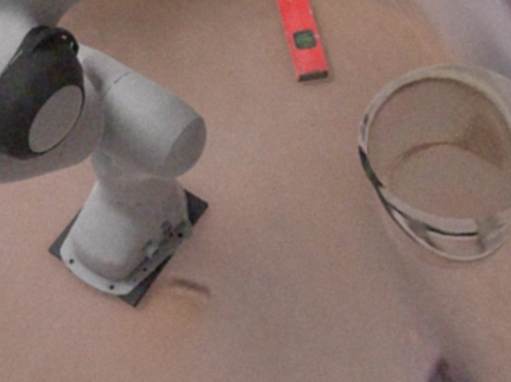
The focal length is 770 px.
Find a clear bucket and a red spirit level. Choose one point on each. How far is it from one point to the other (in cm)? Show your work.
Clear bucket: pixel (429, 130), depth ≈ 137.1 cm
Red spirit level: pixel (310, 62), depth ≈ 145.6 cm
Difference in the image plane ≈ 24.5 cm
Depth difference = 145.6 - 137.1 = 8.5 cm
Total distance = √(difference in the image plane² + depth difference²) = √(24.5² + 8.5²) = 25.9 cm
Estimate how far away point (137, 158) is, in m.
0.958
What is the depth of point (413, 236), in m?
1.212
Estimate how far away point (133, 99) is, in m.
0.961
